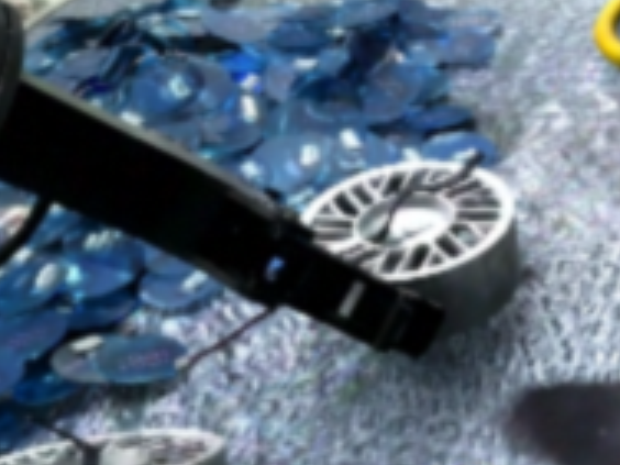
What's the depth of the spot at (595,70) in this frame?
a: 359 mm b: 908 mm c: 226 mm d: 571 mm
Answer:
d
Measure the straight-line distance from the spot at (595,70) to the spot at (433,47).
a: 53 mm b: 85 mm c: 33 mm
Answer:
b
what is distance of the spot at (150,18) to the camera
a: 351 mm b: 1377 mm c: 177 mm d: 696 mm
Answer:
d
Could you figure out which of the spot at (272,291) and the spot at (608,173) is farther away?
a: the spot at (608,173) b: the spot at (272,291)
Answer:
a
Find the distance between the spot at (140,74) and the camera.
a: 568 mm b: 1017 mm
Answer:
a
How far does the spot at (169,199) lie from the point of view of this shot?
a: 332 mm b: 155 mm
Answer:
a
